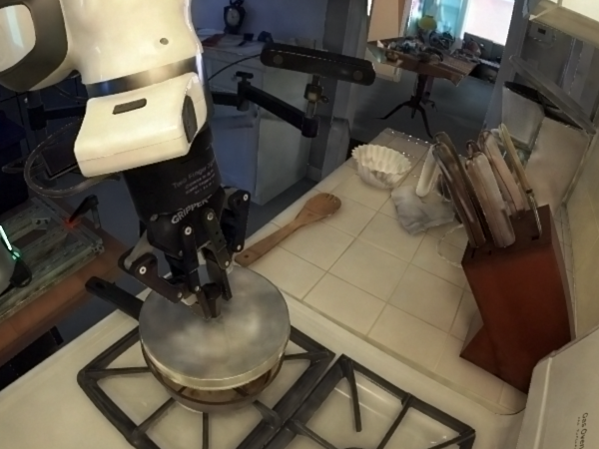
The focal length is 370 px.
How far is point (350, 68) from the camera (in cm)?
50.5
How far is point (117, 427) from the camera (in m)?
0.357
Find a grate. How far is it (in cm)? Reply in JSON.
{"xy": [294, 423], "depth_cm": 37.1}
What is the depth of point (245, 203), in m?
0.338
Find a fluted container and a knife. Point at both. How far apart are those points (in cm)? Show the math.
Fluted container: at (388, 170), depth ≈ 87.5 cm
Knife: at (496, 223), depth ≈ 36.4 cm
Offset in the image plane ≈ 12.2 cm
Depth offset = 87.5 − 36.4 = 51.1 cm
Distance = √(offset in the image plane² + depth offset²) = √(12.2² + 51.1²) = 52.5 cm
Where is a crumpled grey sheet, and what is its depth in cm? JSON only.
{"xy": [411, 222], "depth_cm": 70.8}
